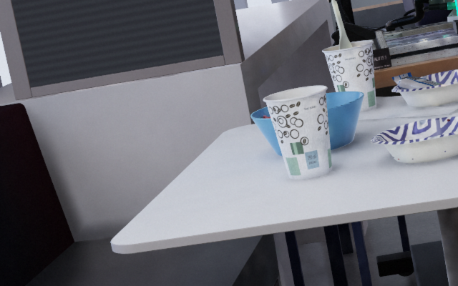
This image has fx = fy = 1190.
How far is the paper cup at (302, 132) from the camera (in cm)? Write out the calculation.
Real size ≈ 7.1 cm
Edges: (276, 138), (328, 128)
Apparent size = √((328 - 276)² + (138 - 128)²) = 53 px
Depth = focal length · real size / apparent size = 1190 · 7.1 / 53 = 159.4 cm
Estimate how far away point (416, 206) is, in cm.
137.5
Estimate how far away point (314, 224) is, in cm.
140.3
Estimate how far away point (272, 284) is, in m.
2.454
